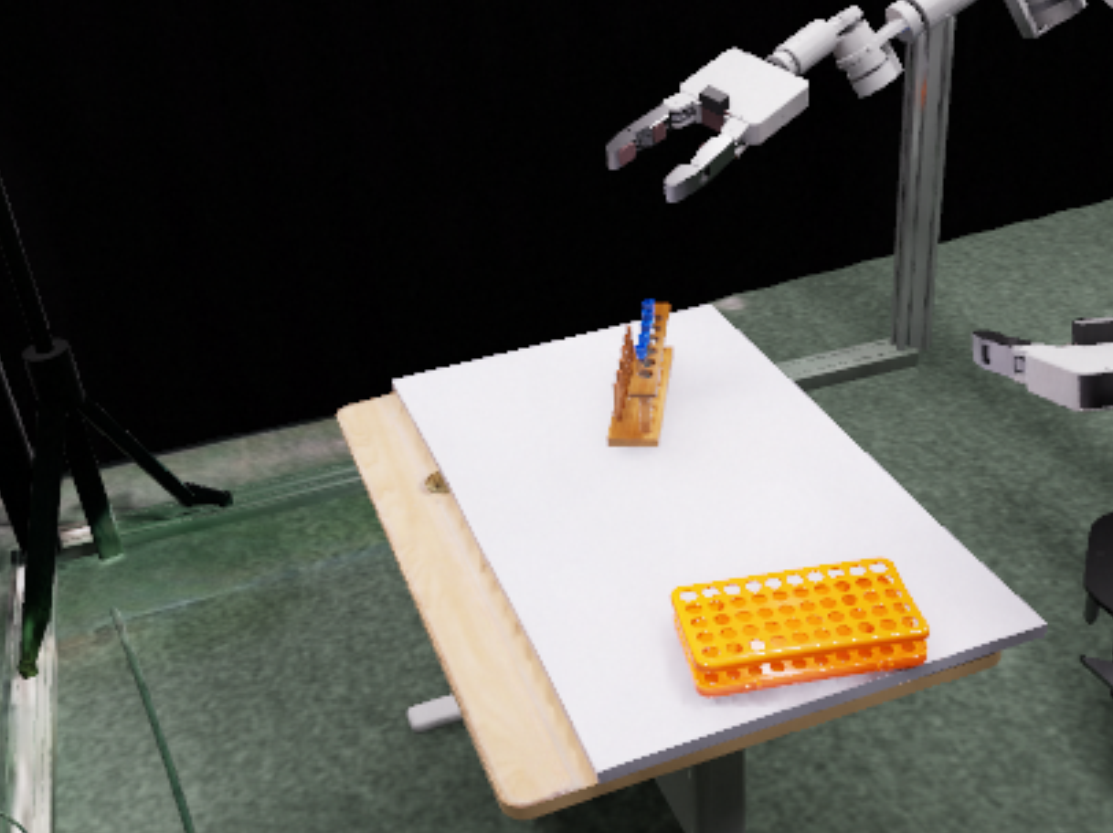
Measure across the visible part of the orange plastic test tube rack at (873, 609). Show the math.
Real span ≈ 24.1 cm
Edges: (679, 644), (918, 607)
Span in pixels = √((918 - 679)² + (644 - 607)²) = 242 px
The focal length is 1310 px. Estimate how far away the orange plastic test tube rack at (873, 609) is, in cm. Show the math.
Distance from the camera = focal length × real span / span in pixels = 1310 × 24.1 / 242 = 130.5 cm
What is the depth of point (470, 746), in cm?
206.4
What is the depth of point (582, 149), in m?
2.901
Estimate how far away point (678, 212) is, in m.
3.062
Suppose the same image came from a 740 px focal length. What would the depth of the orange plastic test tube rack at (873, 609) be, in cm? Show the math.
Distance from the camera = focal length × real span / span in pixels = 740 × 24.1 / 242 = 73.7 cm
